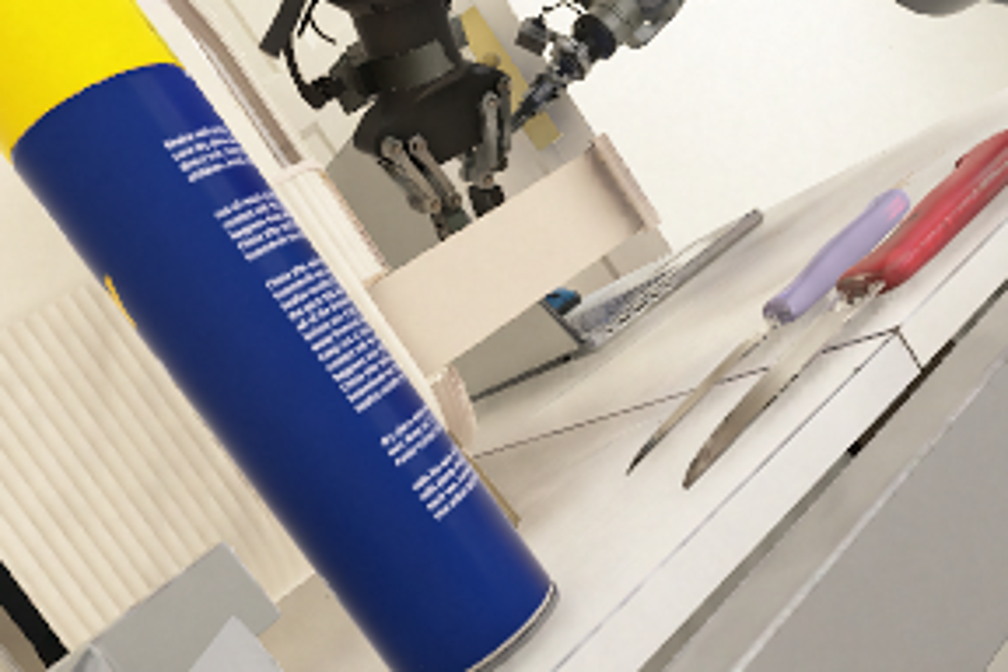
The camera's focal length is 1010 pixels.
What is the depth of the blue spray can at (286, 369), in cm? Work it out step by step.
Real size ≈ 19.9 cm
Edges: (78, 91), (506, 661)
Size in the image = sqrt((506 - 78)^2 + (661 - 91)^2) = 713 px
Depth = focal length * real size / size in the image = 1010 * 19.9 / 713 = 28.2 cm
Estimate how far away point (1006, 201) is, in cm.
44.3
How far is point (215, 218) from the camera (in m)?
0.28
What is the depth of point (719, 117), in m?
2.35
